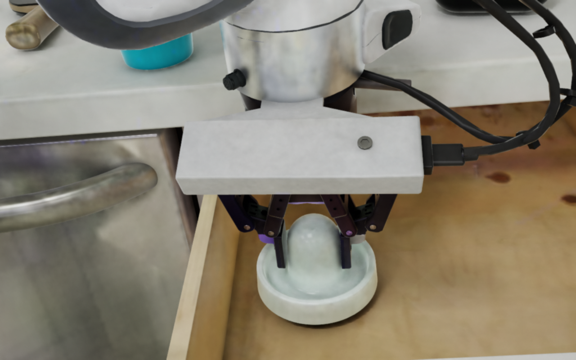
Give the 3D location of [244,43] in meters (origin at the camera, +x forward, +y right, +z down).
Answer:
(0.341, -0.025, -0.077)

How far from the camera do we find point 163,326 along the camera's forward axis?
2.233 feet

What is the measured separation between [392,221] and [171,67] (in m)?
0.251

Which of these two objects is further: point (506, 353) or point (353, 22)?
point (506, 353)

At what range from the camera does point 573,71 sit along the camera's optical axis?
311 mm

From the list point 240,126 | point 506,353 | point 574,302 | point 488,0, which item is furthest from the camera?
point 574,302

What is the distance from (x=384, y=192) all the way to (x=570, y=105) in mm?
105

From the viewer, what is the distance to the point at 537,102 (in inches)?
29.43

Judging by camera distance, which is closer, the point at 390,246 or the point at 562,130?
the point at 390,246

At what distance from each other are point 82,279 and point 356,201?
29.7 centimetres

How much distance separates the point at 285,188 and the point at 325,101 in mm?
73

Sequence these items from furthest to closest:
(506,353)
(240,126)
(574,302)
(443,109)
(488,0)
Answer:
(574,302) → (506,353) → (443,109) → (240,126) → (488,0)

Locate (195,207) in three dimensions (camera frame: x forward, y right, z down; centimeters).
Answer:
(64.8, -9.9, 2.9)

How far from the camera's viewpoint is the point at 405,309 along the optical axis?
493 millimetres

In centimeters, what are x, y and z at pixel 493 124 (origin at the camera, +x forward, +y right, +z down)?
(71.5, 24.1, -6.5)

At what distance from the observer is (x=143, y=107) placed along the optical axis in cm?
50.9

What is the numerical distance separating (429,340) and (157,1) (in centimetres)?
32.4

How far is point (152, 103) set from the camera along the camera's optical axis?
1.662 feet

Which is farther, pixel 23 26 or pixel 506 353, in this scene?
pixel 23 26

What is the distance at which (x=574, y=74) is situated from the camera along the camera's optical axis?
1.022 ft

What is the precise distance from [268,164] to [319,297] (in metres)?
0.198

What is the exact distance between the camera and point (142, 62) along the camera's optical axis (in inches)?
20.52

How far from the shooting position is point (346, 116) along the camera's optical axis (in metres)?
0.336
